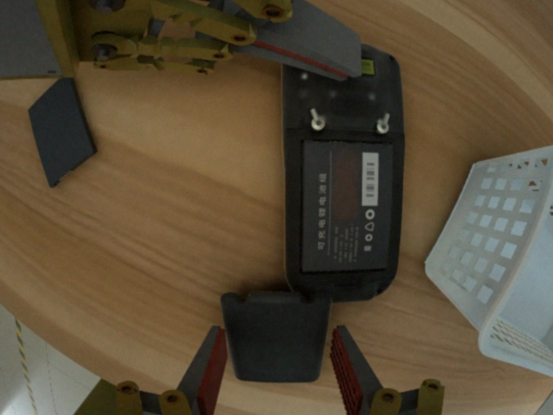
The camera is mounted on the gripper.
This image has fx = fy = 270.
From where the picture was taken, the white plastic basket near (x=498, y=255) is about 0.105 m away.
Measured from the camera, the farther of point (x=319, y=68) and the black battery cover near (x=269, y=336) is the black battery cover near (x=269, y=336).
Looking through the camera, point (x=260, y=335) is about 0.155 m away.
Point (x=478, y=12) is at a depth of 0.148 m.
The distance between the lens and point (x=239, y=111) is 0.159 m.
